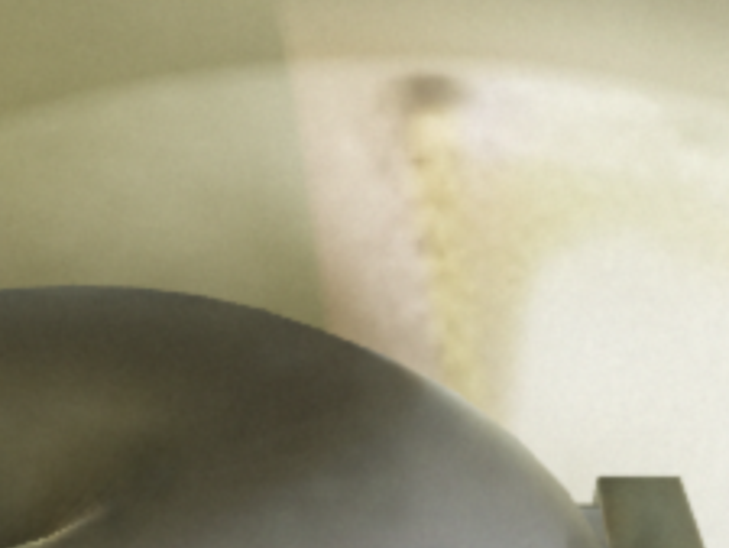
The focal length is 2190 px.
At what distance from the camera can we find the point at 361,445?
0.106m

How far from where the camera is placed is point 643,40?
0.167m

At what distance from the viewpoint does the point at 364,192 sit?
0.157 meters

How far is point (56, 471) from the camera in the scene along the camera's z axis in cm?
10.9

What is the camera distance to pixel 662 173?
0.159m

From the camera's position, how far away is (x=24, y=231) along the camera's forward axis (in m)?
0.153

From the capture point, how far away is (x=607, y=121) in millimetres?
160

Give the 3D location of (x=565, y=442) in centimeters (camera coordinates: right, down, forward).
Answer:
(1.4, 1.2, 15.2)

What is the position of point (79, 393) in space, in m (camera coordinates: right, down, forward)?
(-0.015, 0.006, 0.112)

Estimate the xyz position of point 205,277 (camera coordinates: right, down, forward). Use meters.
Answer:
(-0.011, 0.000, 0.153)

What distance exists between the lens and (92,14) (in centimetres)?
16.6

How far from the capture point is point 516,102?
16.0 cm
